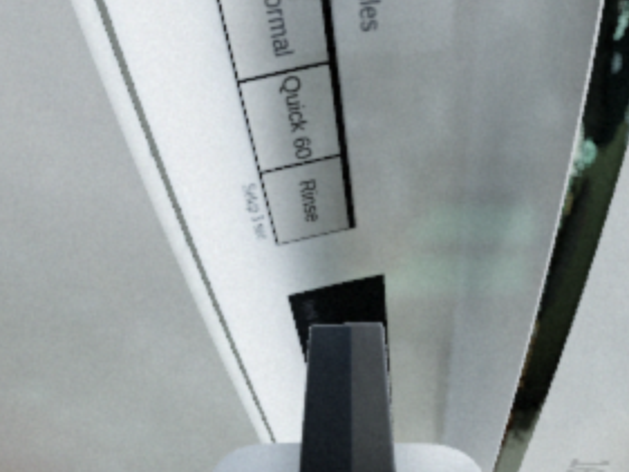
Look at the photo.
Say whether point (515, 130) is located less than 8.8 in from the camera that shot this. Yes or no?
Yes.
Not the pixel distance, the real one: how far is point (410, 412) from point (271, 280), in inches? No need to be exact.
3 in.
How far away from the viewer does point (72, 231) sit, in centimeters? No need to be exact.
14 cm.
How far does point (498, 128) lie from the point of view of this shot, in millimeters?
121 mm.
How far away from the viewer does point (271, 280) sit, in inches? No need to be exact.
6 in.
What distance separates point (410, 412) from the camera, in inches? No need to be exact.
8 in.
